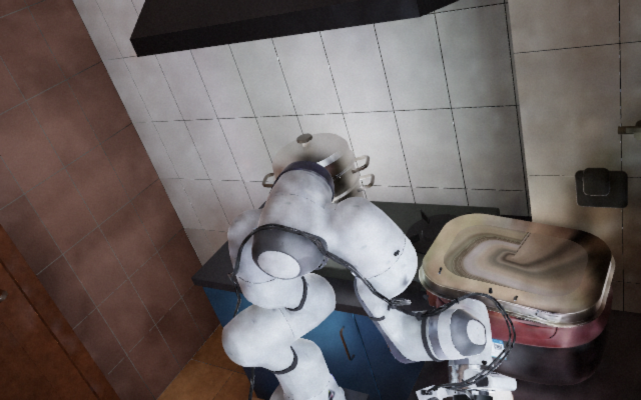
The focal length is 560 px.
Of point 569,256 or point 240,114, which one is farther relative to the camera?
point 240,114

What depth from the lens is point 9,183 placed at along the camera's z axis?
206.0cm

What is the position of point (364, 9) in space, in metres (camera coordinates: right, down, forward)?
(0.088, -0.386, 1.137)

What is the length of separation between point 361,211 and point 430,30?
35.57 inches

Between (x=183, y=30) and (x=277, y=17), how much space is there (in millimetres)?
294

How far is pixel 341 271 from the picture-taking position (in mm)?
1724

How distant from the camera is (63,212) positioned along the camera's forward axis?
224.4 cm

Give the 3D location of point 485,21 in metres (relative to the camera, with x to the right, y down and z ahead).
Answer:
(0.440, -0.477, 1.500)

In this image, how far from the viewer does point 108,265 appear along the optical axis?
7.974ft

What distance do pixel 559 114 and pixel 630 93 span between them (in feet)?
0.444

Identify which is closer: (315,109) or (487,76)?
(487,76)

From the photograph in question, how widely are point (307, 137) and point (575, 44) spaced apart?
2.831 ft

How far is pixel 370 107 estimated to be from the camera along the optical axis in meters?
1.837

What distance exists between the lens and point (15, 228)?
2.086 meters

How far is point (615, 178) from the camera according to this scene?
115.9cm

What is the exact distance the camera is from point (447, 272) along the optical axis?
1240 mm

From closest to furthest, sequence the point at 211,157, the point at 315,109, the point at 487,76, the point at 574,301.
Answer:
the point at 574,301, the point at 487,76, the point at 315,109, the point at 211,157
